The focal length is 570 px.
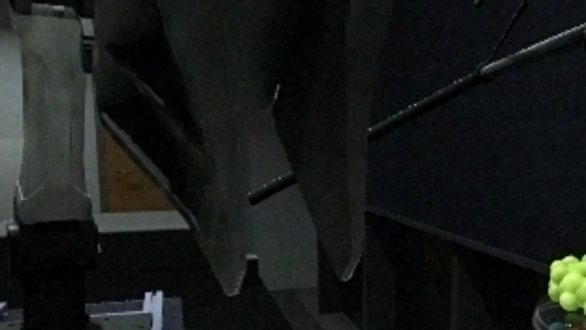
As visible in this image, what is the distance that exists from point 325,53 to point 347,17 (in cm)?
1.4

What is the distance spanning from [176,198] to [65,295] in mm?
504

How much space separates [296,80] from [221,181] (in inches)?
2.43

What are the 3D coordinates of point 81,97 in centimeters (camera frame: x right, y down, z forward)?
(-18.9, -6.0, 53.9)

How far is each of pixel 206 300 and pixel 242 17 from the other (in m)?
0.854

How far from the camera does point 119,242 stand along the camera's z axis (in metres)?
1.216

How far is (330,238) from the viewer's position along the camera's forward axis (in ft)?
0.539

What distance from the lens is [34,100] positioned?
52.2 centimetres

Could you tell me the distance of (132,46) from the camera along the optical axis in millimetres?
174

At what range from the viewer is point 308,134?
18.0 cm

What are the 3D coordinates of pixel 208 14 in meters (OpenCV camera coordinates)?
(-0.020, -0.036, 0.142)

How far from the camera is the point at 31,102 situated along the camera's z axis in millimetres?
523

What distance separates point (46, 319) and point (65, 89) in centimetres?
24.4

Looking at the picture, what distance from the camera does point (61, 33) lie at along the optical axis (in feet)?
1.662

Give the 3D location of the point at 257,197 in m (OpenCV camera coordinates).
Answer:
(-0.065, 0.062, 1.073)

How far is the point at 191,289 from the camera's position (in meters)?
1.063

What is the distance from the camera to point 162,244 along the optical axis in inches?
48.59
